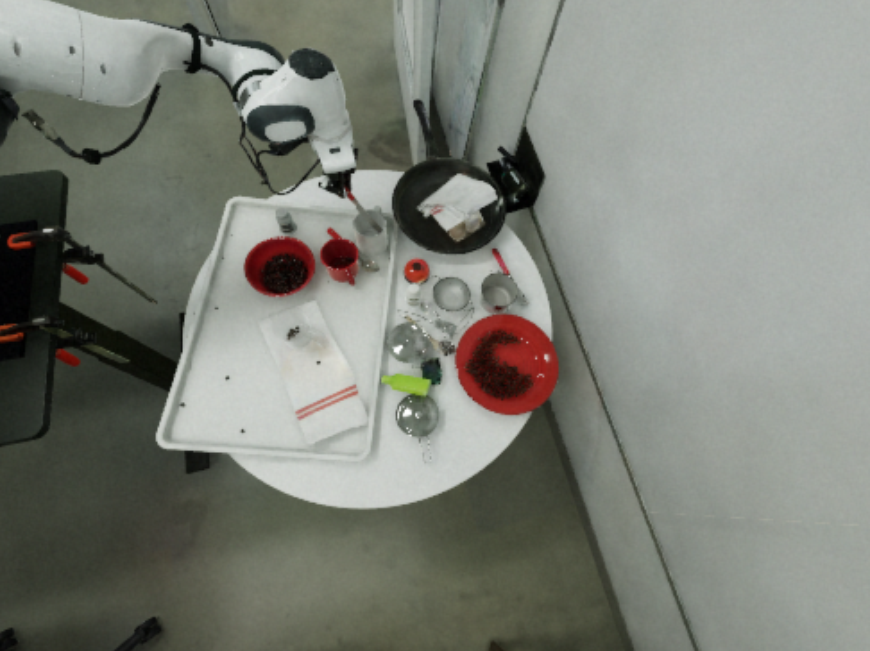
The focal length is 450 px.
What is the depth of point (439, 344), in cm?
111.7
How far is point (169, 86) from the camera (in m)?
2.202
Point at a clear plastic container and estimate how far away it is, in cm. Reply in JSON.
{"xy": [281, 319], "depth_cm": 104.5}
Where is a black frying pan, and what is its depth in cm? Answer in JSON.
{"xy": [417, 179], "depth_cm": 128.2}
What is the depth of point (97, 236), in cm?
188.7
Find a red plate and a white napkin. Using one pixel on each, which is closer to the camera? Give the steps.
Red plate: pixel (536, 358), depth ≈ 114.9 cm
White napkin: pixel (332, 408), depth ≈ 103.3 cm
Compare the depths: 103.3 < 114.9
Closer: white napkin
